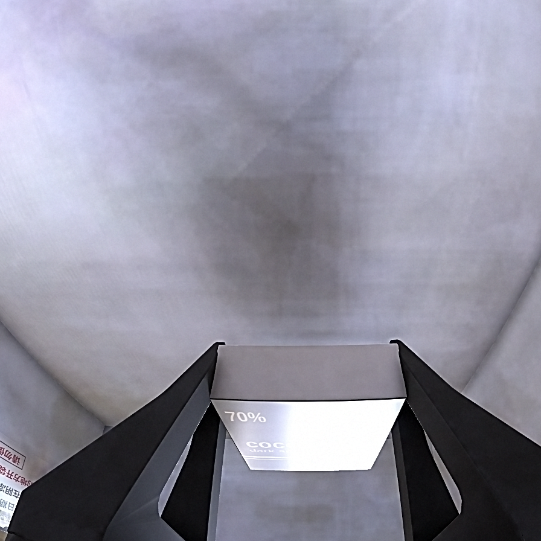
Which is nearer to the camera, would you say: pixel (391, 333) or the cocoa bar box seen at (299, 394)?

The cocoa bar box seen at (299, 394)

Answer this for the image: pixel (0, 432) closer to the camera than pixel (18, 247)?

No

What depth would a depth sensor at the camera report for pixel (41, 166)? A rough figure will do.

About 10 centimetres

Which sits closer to the camera, pixel (406, 331) or pixel (205, 34), in this frame?

Pixel (205, 34)

How long would a straight line from pixel (0, 432) to the cocoa bar box seen at (299, 394) be? A rough figure will do.

About 20 centimetres

I want to know how far pixel (205, 34) is from pixel (406, 331). A rough figure will do.

About 14 centimetres

